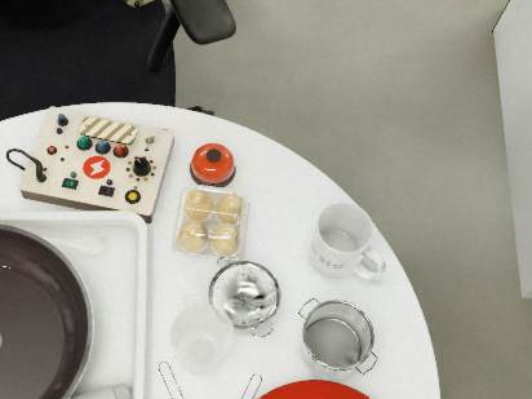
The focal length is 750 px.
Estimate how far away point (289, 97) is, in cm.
213.9
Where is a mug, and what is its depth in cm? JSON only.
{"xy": [338, 231], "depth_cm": 113.8}
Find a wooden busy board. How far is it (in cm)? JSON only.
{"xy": [72, 155], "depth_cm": 111.2}
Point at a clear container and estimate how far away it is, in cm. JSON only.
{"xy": [202, 341], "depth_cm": 103.9}
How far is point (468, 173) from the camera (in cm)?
210.4
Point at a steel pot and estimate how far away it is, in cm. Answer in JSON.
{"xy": [338, 338], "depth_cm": 106.8}
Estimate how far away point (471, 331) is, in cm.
189.2
